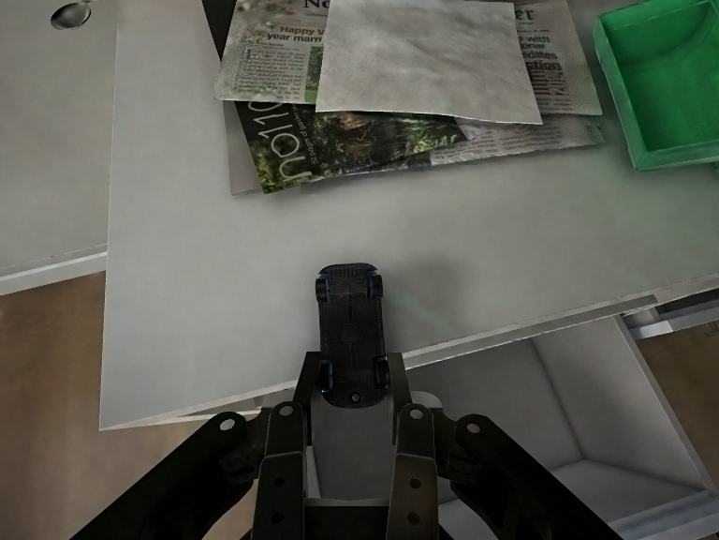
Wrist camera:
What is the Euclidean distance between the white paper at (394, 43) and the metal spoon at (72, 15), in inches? About 11.1 inches
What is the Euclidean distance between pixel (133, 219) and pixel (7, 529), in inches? About 34.4 inches
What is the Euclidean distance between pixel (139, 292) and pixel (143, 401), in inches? About 2.5 inches
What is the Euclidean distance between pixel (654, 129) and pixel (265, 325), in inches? About 12.2 inches
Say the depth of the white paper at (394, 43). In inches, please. About 9.1 inches
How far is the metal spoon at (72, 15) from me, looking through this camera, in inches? About 11.0 inches
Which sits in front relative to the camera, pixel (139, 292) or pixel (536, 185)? Pixel (139, 292)
